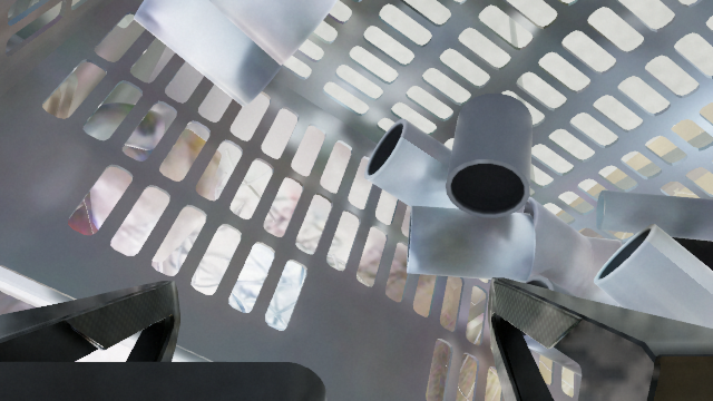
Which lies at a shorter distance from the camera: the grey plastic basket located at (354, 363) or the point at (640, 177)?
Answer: grey plastic basket located at (354, 363)
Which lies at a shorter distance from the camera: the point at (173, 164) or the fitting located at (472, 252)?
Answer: fitting located at (472, 252)
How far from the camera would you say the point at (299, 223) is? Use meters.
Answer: 0.28
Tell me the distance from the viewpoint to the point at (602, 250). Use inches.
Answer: 13
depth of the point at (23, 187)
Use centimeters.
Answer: 22
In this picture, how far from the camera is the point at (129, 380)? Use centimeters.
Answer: 7
